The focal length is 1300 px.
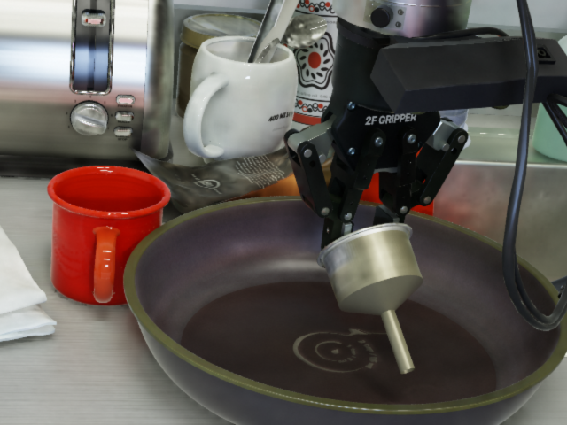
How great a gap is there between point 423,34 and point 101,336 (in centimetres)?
32.5

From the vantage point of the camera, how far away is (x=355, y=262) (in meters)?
0.871

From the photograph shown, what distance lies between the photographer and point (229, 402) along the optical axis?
0.810 meters

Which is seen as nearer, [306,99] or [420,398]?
[420,398]

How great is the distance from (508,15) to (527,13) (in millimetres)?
778

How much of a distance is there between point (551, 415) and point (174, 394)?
26.1 centimetres

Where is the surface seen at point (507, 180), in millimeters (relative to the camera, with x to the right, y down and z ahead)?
(234, -34, 1360)

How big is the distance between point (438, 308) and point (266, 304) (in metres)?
0.137

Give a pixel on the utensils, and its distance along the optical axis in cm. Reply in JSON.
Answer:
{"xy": [306, 24], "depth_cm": 127.8}

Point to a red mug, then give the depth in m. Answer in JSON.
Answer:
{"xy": [91, 259], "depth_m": 0.957}

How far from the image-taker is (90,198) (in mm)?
1019

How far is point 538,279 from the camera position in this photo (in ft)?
3.161

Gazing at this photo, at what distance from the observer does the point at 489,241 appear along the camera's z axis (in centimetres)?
101.4

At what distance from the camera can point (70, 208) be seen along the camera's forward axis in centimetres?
94.1

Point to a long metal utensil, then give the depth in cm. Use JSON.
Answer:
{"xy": [285, 13], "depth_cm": 125.5}

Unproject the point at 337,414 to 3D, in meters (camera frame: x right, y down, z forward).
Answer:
(0.033, 0.122, 0.782)

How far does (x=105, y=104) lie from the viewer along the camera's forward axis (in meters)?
1.153

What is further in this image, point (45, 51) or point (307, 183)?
point (45, 51)

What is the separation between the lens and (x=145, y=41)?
114.7 centimetres

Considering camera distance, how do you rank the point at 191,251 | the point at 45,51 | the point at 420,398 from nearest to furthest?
the point at 420,398 < the point at 191,251 < the point at 45,51
